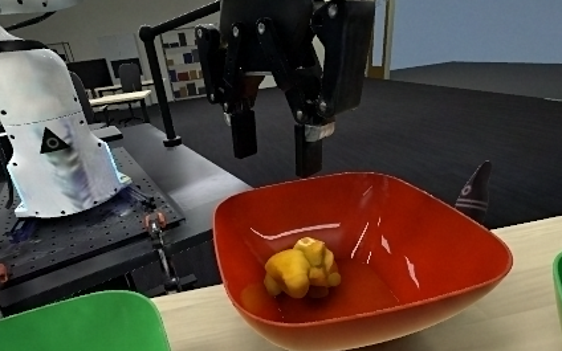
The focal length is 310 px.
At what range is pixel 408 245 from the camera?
30.2 centimetres

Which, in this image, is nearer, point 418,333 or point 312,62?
point 312,62

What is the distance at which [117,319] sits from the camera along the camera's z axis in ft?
0.628

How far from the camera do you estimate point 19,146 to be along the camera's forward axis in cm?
42.8

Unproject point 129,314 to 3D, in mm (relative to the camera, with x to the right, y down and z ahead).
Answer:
(-103, 95, 191)

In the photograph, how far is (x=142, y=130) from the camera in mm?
1211

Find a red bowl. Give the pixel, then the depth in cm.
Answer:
(375,216), 34.6 cm

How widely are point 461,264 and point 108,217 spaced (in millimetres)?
503

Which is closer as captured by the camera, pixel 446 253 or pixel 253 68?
pixel 253 68

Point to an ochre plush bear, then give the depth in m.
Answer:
[293,276], 0.260 m

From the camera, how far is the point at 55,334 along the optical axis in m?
0.182

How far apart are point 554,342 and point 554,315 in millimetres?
31

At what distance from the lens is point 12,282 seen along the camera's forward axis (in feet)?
1.180

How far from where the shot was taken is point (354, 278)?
308 millimetres

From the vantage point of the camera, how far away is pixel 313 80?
0.217 metres

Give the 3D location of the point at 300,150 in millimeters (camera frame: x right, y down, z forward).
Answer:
(10, -14, 218)

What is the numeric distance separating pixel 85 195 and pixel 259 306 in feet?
1.228

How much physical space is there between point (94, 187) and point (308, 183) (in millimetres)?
356
